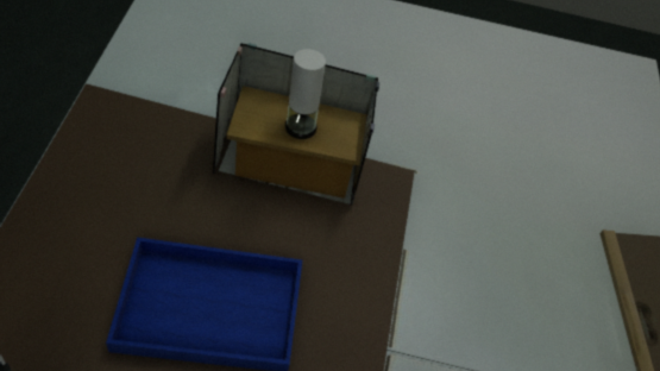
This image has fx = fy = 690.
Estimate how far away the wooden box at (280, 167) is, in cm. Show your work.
Physical size: about 24.3 cm
Endpoints: (235, 158), (349, 181)
Size in the image = sqrt((349 - 235)^2 + (181 - 158)^2) = 116 px
Depth = focal length * physical size / size in the image = 690 * 24.3 / 116 = 144.5 cm
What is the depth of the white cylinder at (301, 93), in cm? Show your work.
Physical size: about 5.9 cm
Endpoints: (290, 92), (321, 96)
Size in the image = sqrt((321 - 290)^2 + (96 - 92)^2) = 31 px
Depth = focal length * physical size / size in the image = 690 * 5.9 / 31 = 131.3 cm
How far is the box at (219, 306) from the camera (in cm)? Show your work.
Physical size: about 32.3 cm
Endpoints: (120, 294), (295, 316)
Size in the image = sqrt((295 - 120)^2 + (316 - 294)^2) = 176 px
Depth = focal length * physical size / size in the image = 690 * 32.3 / 176 = 126.6 cm
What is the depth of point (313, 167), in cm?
144.7
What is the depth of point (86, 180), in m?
1.424
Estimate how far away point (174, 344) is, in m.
1.259
